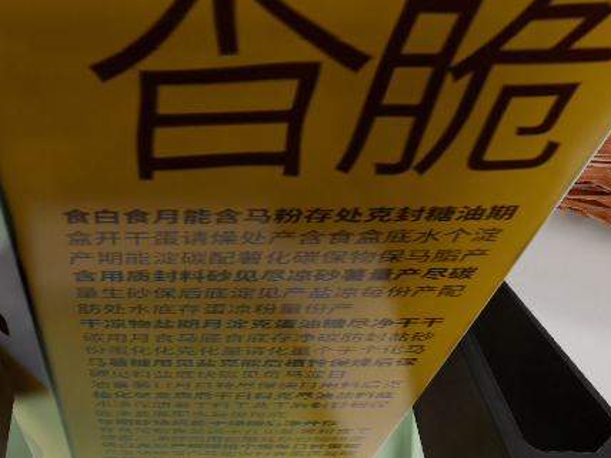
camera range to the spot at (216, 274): 6.1 centimetres
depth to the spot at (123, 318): 6.6 centimetres
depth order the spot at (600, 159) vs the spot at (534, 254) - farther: the spot at (534, 254)
